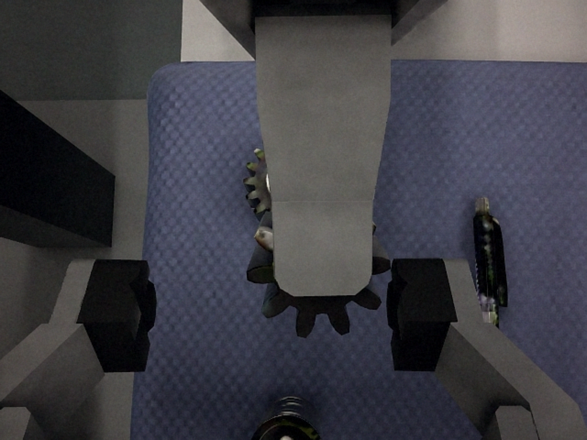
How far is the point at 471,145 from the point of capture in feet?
1.066

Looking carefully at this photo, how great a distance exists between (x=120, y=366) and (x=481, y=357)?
0.228ft

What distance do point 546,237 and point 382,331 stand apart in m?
0.099

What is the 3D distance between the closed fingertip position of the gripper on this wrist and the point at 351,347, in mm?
191

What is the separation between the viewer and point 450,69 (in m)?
0.336

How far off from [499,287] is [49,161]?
2.425 ft

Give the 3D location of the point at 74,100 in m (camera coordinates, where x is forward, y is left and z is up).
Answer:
(1.198, 0.437, 0.239)

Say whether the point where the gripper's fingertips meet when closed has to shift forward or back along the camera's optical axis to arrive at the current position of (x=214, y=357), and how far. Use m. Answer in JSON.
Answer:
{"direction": "forward", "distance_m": 0.181}

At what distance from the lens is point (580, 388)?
0.301 meters

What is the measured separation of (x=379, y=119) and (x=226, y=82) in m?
0.255

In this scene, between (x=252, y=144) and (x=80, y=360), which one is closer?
(x=80, y=360)

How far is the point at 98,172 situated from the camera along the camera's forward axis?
1075 millimetres

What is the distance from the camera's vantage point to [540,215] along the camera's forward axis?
0.317m

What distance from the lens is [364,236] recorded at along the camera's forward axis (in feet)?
0.355

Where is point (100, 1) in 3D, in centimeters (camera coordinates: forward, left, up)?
(124.7, 40.1, 45.4)

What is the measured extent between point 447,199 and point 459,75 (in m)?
0.071

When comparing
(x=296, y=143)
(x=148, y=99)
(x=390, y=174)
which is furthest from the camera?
(x=148, y=99)

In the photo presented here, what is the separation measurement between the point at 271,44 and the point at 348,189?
0.028 metres

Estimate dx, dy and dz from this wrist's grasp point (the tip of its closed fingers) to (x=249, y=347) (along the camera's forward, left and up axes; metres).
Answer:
(0.181, 0.018, -0.055)

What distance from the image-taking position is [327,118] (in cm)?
9.5

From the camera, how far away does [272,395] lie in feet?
1.003

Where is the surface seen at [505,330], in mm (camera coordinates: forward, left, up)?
(307, -109, -57)

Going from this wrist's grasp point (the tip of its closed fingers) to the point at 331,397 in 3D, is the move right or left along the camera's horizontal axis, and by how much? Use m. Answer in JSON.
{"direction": "right", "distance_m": 0.024}

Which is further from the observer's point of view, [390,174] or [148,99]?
[148,99]

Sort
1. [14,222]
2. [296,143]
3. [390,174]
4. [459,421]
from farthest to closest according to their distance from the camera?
[14,222] > [390,174] > [459,421] > [296,143]

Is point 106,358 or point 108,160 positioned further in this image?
point 108,160

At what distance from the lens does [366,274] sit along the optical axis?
10.9cm
